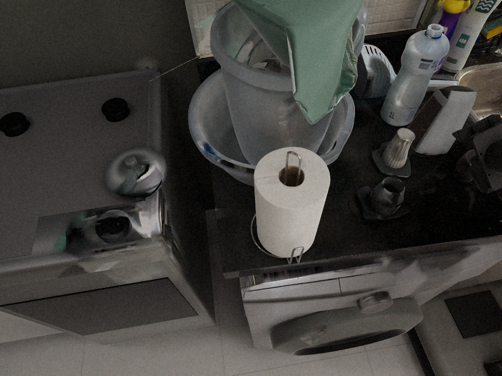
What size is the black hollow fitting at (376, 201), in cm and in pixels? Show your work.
Actual size ≈ 9.6 cm
Opposite edges: (360, 206), (403, 193)
Apparent size = √((403 − 360)² + (206 − 193)²) = 45 px
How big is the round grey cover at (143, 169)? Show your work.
Actual size ≈ 14.5 cm
Opposite edges: (107, 187), (165, 159)
Apparent size = √((165 − 107)² + (187 − 159)²) = 64 px
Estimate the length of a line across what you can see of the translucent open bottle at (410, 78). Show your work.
Actual size ≈ 24.7 cm
Opposite edges: (387, 123), (439, 24)
Apparent size = √((439 − 387)² + (123 − 24)²) = 112 px
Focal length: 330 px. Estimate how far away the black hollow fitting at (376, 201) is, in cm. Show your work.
Distance = focal length × actual size ÷ apparent size = 330 × 9.6 ÷ 45 = 70.4 cm
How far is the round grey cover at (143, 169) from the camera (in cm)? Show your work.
Distance = focal length × actual size ÷ apparent size = 330 × 14.5 ÷ 64 = 74.8 cm
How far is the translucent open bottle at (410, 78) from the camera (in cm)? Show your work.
Distance = focal length × actual size ÷ apparent size = 330 × 24.7 ÷ 112 = 72.8 cm
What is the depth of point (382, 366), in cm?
139.1
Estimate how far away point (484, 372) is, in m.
1.197
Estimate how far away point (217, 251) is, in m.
1.708
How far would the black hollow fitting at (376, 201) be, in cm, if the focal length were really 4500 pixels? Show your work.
Distance = focal length × actual size ÷ apparent size = 4500 × 9.6 ÷ 45 = 960.0 cm
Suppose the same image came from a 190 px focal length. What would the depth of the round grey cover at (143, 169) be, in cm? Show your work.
Distance = focal length × actual size ÷ apparent size = 190 × 14.5 ÷ 64 = 43.0 cm
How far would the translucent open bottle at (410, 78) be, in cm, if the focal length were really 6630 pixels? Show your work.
Distance = focal length × actual size ÷ apparent size = 6630 × 24.7 ÷ 112 = 1462.2 cm
